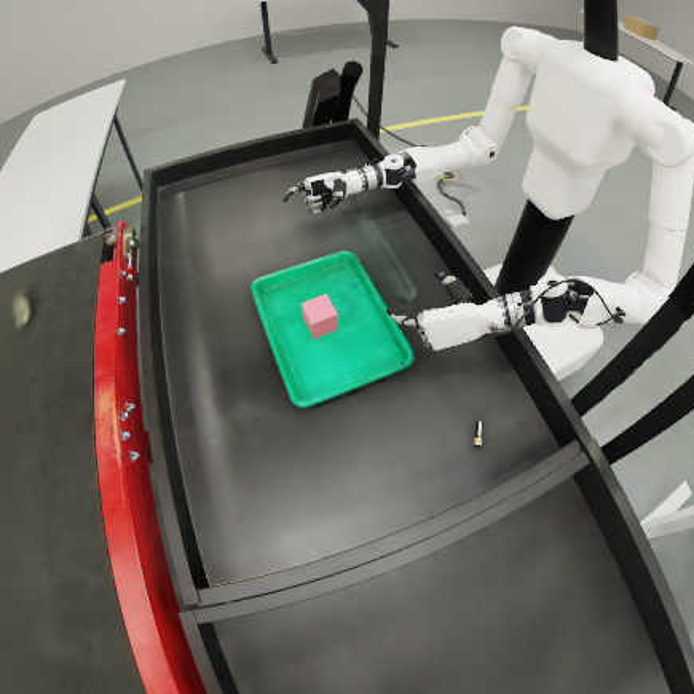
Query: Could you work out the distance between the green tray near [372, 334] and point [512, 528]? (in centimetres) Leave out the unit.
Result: 49.0
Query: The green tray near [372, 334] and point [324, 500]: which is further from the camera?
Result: green tray near [372, 334]
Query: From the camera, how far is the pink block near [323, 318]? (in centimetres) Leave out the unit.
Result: 79.8
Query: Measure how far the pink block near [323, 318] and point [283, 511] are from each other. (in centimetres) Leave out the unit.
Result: 38.4
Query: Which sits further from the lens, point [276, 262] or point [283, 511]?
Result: point [276, 262]
